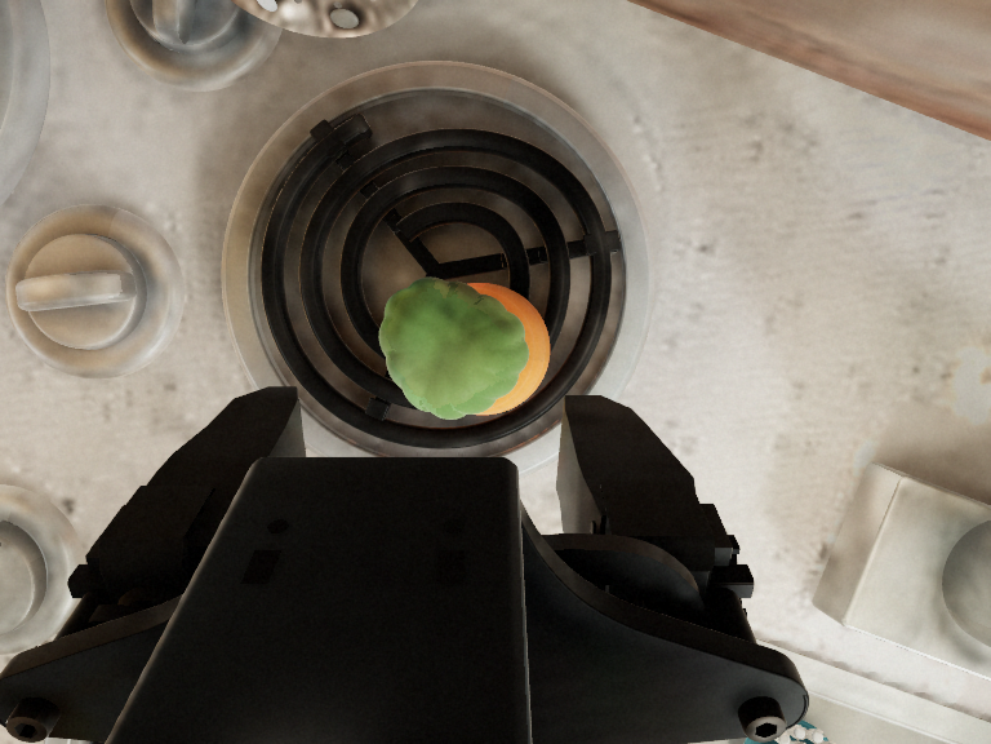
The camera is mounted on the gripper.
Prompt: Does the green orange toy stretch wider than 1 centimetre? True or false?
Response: true

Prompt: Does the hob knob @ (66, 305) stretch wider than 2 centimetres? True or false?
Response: true

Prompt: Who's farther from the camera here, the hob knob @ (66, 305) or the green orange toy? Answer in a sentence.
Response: The hob knob is deeper.

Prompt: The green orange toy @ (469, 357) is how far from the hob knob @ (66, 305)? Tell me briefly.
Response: About 12.9 centimetres apart.

